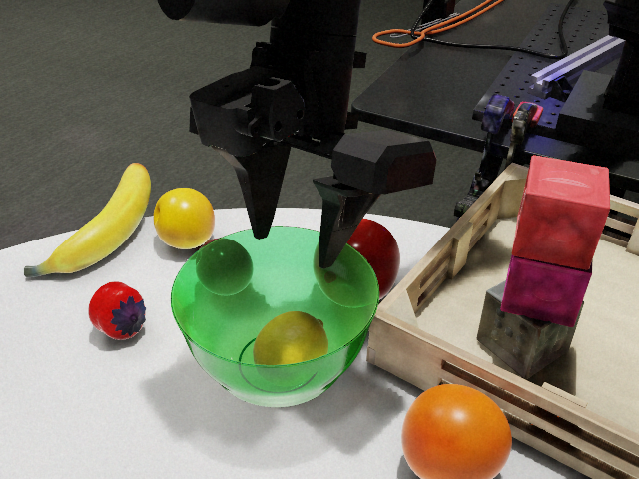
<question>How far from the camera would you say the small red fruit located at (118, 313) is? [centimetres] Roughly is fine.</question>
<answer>54</answer>
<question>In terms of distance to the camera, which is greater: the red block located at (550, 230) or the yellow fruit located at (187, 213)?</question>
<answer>yellow fruit</answer>
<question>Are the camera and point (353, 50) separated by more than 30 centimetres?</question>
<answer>Yes</answer>
